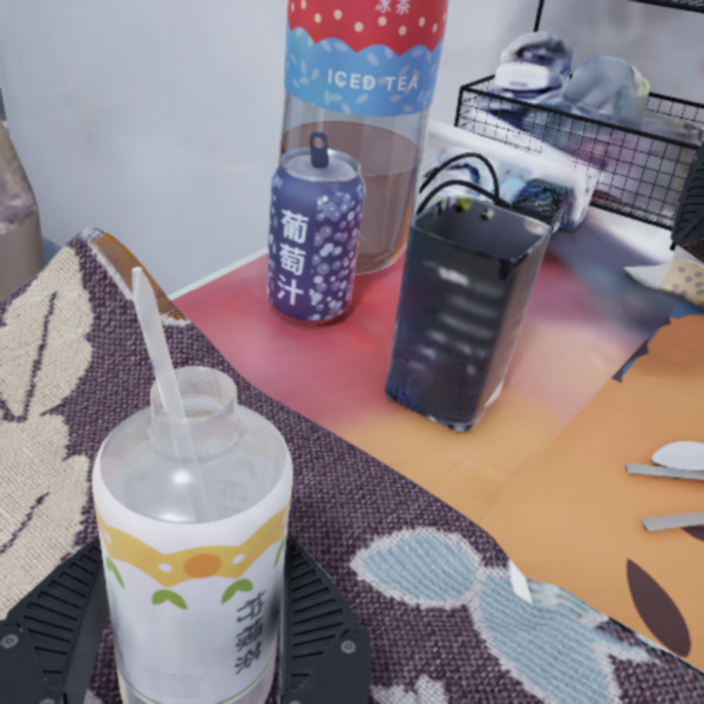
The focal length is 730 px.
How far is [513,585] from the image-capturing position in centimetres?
36.9

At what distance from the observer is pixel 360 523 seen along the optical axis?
1.237ft

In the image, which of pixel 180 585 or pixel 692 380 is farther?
pixel 692 380

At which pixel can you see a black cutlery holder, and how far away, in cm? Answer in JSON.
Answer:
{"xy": [465, 333], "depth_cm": 41.6}

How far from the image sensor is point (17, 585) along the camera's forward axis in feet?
1.108

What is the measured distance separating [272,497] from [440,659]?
15.4cm

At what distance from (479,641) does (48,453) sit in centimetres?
24.6

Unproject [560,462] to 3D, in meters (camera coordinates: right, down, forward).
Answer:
(0.127, 0.068, 0.445)

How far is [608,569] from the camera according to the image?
0.384 meters

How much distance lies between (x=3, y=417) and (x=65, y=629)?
0.205 meters

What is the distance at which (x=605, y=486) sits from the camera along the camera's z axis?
43.3 centimetres

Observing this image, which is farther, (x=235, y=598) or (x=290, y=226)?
(x=290, y=226)

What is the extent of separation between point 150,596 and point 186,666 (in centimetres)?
3.7

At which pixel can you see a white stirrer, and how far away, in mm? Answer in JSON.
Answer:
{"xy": [145, 310], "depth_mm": 199}

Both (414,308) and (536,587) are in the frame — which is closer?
(536,587)

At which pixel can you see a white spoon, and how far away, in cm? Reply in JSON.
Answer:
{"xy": [666, 457], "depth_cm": 45.4}

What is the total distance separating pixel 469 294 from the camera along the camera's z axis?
40.2 cm

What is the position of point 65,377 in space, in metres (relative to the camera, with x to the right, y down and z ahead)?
(-0.172, 0.015, 0.436)

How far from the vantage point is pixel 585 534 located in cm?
40.2

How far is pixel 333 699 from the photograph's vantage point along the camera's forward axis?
223 millimetres

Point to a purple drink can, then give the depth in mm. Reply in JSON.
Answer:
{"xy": [318, 264], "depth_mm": 495}
